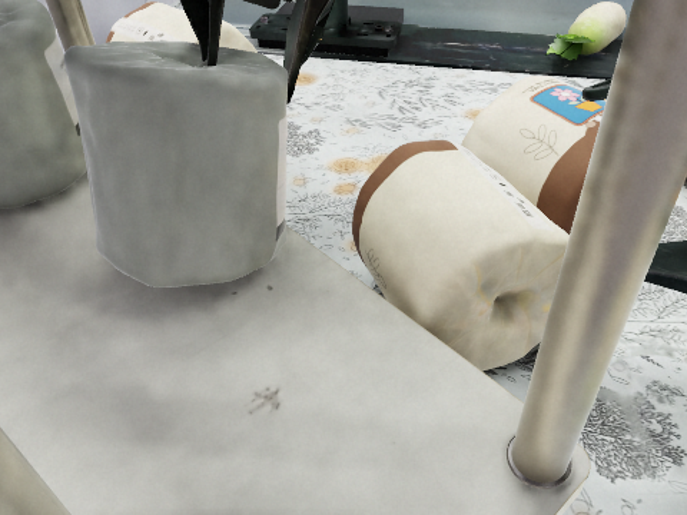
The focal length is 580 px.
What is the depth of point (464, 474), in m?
0.258
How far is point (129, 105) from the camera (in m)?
0.260
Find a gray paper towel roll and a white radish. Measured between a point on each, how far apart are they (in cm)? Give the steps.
Gray paper towel roll: pixel (168, 128), depth ≈ 26.6 cm
White radish: pixel (597, 35), depth ≈ 73.2 cm
Difference in the image plane ≈ 43.7 cm
Depth difference = 73.2 − 26.6 = 46.6 cm
Total distance = √(difference in the image plane² + depth difference²) = √(43.7² + 46.6²) = 63.9 cm
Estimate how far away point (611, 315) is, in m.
0.180
